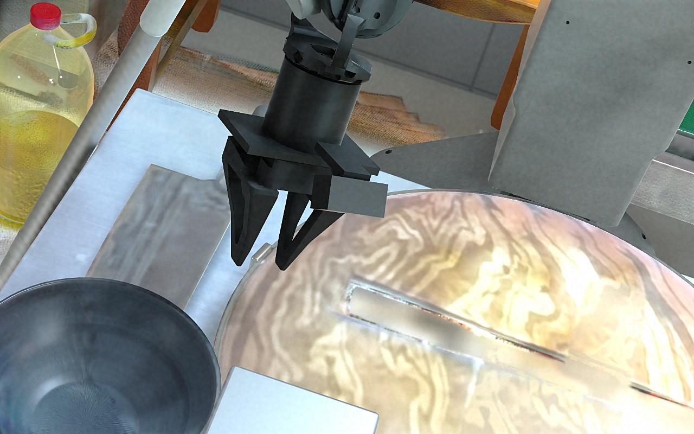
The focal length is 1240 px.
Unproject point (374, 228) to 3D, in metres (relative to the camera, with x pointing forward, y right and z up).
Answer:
(1.058, 0.024, -0.010)

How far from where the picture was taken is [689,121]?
1.78m

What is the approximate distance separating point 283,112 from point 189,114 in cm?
41.0

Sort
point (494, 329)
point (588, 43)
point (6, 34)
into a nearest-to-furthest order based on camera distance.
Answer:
point (494, 329) → point (588, 43) → point (6, 34)

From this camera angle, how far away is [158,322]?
0.91 m

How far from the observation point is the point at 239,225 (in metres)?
0.89

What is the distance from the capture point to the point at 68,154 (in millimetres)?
1180

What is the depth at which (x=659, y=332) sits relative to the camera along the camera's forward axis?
103.9cm

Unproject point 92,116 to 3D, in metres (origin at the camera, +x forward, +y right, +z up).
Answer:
(1.140, -0.234, 0.093)

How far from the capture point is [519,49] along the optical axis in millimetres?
2544

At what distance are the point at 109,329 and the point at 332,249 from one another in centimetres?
20.5

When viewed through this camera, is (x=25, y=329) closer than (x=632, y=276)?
Yes

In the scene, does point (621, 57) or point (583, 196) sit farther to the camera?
point (583, 196)

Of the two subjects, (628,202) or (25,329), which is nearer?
(25,329)

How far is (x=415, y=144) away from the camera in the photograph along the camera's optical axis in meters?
1.95

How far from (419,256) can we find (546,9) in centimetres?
41.7

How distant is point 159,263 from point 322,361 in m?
0.21

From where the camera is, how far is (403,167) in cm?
190.6

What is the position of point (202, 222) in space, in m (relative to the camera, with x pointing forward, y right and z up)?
(1.117, -0.130, -0.005)

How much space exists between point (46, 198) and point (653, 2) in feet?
2.13

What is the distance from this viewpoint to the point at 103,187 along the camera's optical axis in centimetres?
113.4

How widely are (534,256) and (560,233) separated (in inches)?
1.81

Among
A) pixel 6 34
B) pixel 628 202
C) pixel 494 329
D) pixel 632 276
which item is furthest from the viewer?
pixel 6 34
